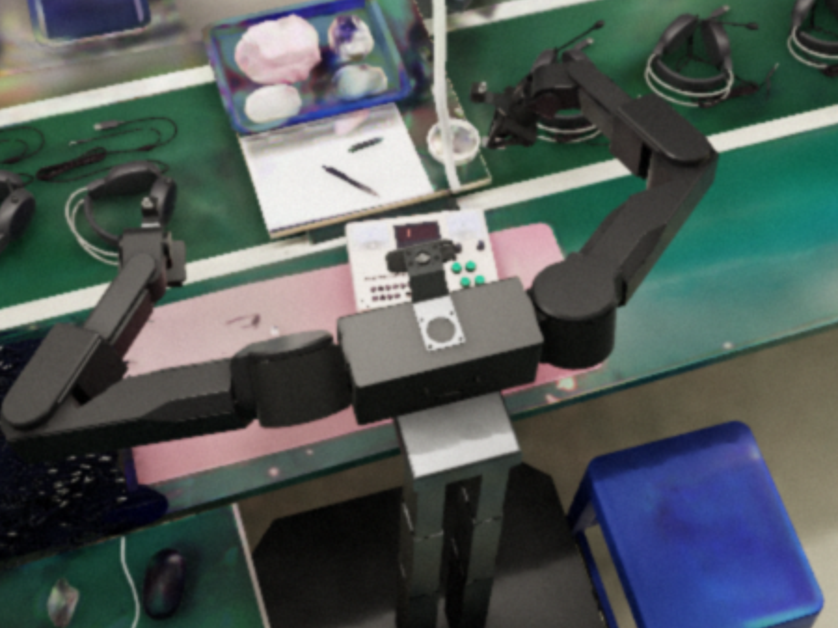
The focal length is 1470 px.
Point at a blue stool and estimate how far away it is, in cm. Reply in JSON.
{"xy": [727, 543], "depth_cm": 264.2}
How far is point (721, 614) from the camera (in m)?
2.569
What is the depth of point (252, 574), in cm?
225.8
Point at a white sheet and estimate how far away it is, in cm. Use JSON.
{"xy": [393, 159], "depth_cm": 265.3}
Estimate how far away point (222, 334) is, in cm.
249.9
